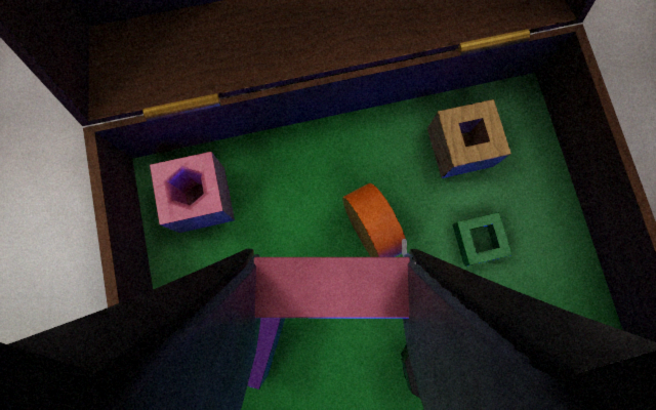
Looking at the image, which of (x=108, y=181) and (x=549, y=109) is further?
(x=549, y=109)

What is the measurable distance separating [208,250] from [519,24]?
0.544 ft

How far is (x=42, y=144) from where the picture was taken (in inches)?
8.65

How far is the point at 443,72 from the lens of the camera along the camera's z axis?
0.198m

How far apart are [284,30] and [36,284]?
6.36 inches

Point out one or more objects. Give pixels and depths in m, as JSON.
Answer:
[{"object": "pink rectangular block", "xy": [341, 294], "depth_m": 0.085}]

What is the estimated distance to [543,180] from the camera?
21.3cm

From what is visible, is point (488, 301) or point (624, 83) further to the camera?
point (624, 83)

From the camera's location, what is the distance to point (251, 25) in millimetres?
193

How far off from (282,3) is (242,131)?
59mm

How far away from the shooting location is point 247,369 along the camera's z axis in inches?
3.14

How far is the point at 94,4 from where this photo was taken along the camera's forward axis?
0.188 metres

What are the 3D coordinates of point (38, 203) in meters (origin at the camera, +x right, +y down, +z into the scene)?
(-0.138, -0.001, 0.214)

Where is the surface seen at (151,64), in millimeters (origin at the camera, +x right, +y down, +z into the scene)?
(-73, -58, 186)

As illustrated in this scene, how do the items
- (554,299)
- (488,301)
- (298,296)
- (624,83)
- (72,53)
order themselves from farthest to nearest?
(624,83) → (554,299) → (72,53) → (298,296) → (488,301)

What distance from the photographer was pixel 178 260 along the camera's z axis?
20.4 cm

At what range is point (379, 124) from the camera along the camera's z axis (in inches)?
8.55

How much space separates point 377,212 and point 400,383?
0.078 meters
